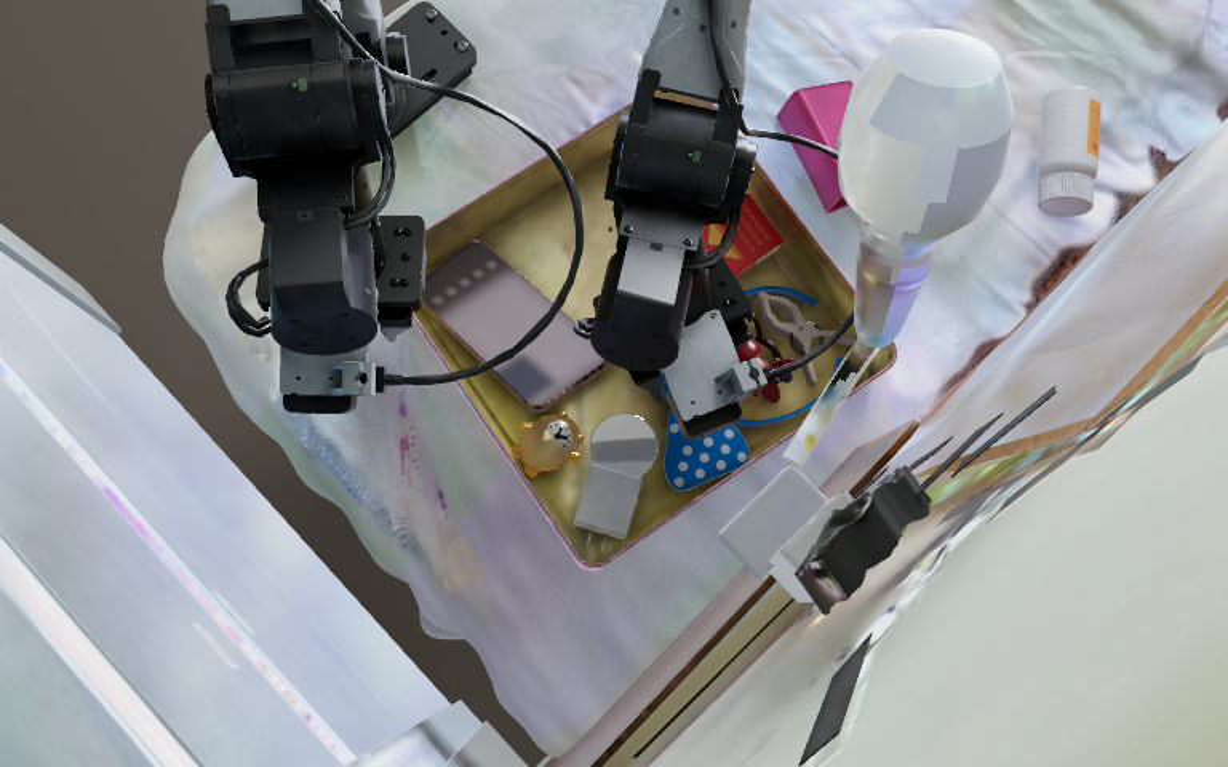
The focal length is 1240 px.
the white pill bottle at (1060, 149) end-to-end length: 7.6 centimeters
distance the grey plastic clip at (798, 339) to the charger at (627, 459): 16.8 centimeters
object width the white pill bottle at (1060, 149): 4.7 centimeters
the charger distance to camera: 96.9 centimeters
